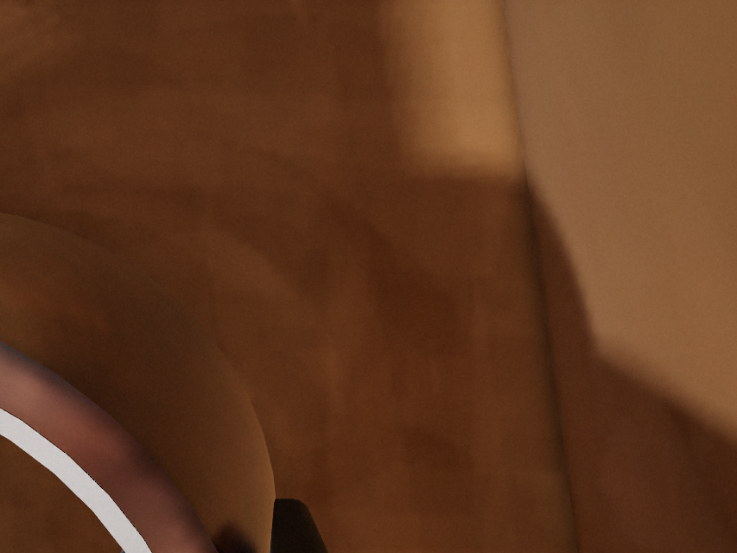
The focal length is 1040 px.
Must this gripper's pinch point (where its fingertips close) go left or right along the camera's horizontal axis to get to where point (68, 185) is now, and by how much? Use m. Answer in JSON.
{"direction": "left", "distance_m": 0.037}

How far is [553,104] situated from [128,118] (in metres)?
0.073

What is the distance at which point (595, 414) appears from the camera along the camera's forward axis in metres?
0.178

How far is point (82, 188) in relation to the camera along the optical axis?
0.182 metres

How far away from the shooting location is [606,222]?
154 mm

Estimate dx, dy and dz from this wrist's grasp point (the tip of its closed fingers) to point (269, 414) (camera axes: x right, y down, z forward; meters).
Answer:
(-0.003, -0.005, 0.079)

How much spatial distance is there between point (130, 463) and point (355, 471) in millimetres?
112

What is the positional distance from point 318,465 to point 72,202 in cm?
6.6

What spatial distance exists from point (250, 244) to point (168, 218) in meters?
0.015

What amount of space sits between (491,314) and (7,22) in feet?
0.329

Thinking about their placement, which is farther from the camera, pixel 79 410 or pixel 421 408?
pixel 421 408

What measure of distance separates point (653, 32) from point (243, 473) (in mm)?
71

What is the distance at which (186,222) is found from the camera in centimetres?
18.6

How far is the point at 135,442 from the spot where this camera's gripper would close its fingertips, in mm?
30

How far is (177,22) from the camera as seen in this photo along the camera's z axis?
179 mm

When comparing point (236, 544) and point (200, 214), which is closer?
point (236, 544)

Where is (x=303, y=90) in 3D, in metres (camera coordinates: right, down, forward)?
(-0.011, -0.033, 0.184)

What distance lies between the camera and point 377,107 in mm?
187

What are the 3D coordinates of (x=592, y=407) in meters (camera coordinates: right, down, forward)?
(0.038, 0.022, 0.179)

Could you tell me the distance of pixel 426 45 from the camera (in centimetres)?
18.6

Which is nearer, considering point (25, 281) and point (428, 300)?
point (25, 281)

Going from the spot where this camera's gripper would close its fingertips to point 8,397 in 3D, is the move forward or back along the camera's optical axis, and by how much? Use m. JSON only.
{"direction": "back", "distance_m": 0.027}

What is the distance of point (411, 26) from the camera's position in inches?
7.29

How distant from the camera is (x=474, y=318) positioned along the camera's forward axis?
19.6cm

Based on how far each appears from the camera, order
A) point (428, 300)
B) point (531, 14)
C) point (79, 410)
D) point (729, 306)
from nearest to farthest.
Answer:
point (79, 410) < point (729, 306) < point (531, 14) < point (428, 300)

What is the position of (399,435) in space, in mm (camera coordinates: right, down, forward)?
(6, 30, 199)

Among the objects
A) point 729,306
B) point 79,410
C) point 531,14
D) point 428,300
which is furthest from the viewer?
point 428,300
